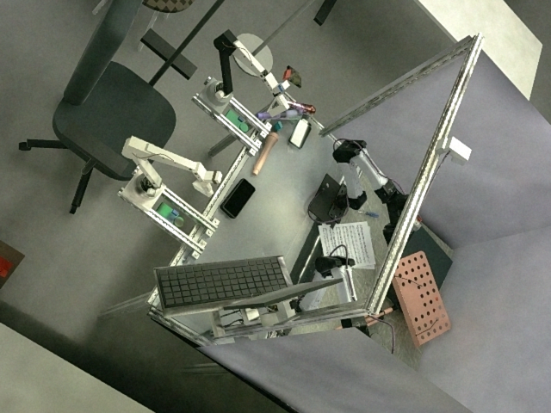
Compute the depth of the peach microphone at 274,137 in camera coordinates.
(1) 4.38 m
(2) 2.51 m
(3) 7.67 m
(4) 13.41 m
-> 2
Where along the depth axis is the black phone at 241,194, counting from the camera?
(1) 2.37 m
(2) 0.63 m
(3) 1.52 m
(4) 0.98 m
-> 1
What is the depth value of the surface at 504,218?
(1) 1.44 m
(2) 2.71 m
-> 2
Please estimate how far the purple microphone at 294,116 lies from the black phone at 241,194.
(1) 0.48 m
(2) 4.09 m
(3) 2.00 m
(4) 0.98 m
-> 1
